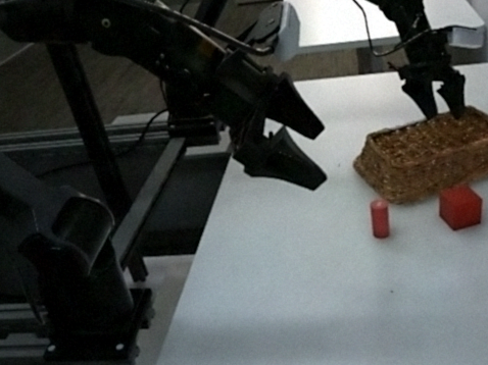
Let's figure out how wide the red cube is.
7.7 cm
